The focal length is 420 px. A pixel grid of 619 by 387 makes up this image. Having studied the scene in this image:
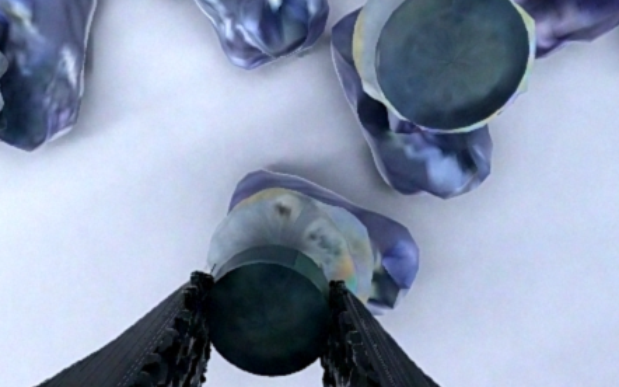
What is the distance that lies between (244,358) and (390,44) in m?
0.072

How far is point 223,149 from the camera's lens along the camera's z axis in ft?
0.490

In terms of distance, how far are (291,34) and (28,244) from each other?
0.130 metres

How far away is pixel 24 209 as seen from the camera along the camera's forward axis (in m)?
0.153

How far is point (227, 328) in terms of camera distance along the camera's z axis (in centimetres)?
9.1

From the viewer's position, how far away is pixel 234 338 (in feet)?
0.299

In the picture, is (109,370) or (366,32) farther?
(366,32)

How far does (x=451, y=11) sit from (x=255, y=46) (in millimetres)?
68

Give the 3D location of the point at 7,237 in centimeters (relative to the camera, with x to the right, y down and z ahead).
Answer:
(-11.7, 1.7, 15.6)

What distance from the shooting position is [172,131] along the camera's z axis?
14.7 centimetres

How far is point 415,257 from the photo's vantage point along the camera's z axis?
136 mm

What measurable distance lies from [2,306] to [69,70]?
0.103 metres

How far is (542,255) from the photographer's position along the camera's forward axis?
0.537ft

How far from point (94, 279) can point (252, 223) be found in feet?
0.321

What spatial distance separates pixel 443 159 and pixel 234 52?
7.3cm

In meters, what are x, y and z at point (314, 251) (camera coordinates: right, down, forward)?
(0.001, 0.013, 0.098)

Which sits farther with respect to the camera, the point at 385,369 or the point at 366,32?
the point at 366,32

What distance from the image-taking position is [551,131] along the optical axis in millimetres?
151

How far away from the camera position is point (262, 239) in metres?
0.098

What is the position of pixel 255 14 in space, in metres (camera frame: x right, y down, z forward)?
(-0.015, -0.049, 0.110)
